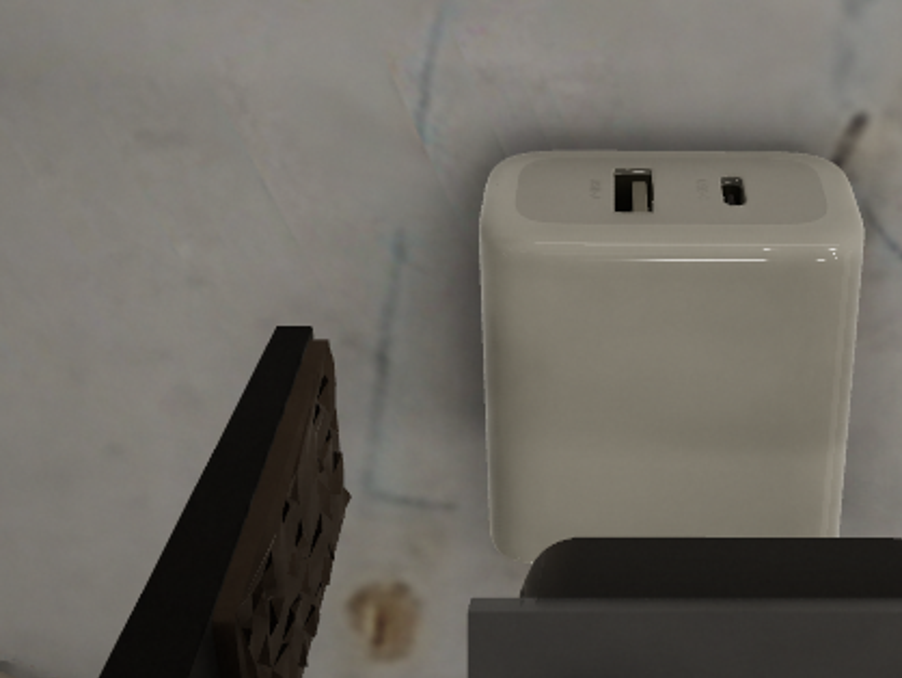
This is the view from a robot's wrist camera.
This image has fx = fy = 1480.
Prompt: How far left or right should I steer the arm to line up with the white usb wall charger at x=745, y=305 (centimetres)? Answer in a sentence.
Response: Seen from the wrist camera, the white usb wall charger at x=745, y=305 is offset from the fingertips by 0.8 centimetres right.

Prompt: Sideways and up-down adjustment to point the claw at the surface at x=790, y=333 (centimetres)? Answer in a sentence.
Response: Centering the claw on the surface at x=790, y=333 means moving it 1.4 centimetres right and 0.6 centimetres up.

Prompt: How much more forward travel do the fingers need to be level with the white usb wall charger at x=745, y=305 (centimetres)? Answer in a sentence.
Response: Counting only the direction the gripper points, the white usb wall charger at x=745, y=305 is ahead of the jaw tips by 1.0 centimetres.

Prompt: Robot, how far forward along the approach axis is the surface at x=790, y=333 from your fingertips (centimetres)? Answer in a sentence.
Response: Depth-wise, along the approach, the surface at x=790, y=333 lies in front of the fingers by 1.0 centimetres.

